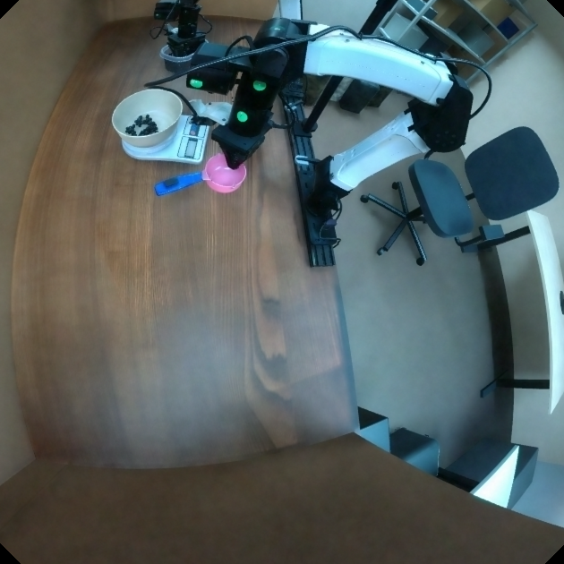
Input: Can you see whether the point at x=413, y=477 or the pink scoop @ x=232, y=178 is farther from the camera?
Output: the pink scoop @ x=232, y=178
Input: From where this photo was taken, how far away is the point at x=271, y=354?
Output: 55.3cm
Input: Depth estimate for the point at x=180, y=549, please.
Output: 20.1cm
